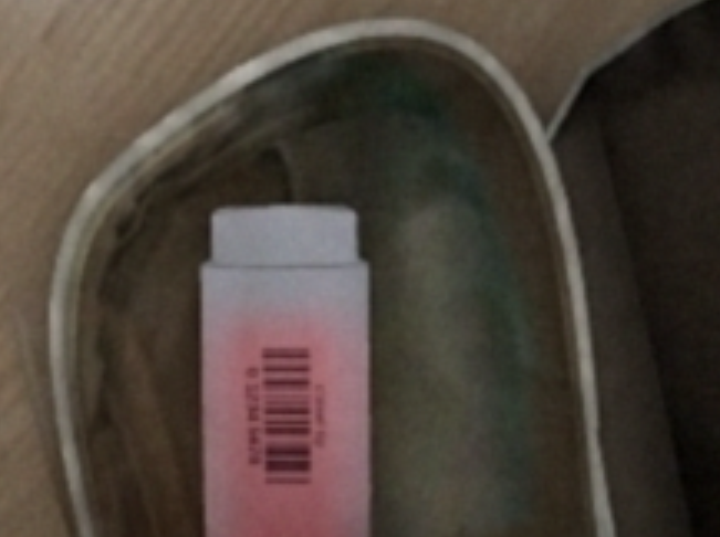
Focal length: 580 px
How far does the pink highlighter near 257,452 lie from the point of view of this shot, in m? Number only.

0.083

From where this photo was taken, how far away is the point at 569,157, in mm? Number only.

111

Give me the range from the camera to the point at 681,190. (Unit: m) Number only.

0.108

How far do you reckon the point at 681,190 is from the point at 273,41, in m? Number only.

0.082

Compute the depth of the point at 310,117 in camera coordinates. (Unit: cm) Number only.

10.8

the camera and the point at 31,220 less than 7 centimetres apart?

No

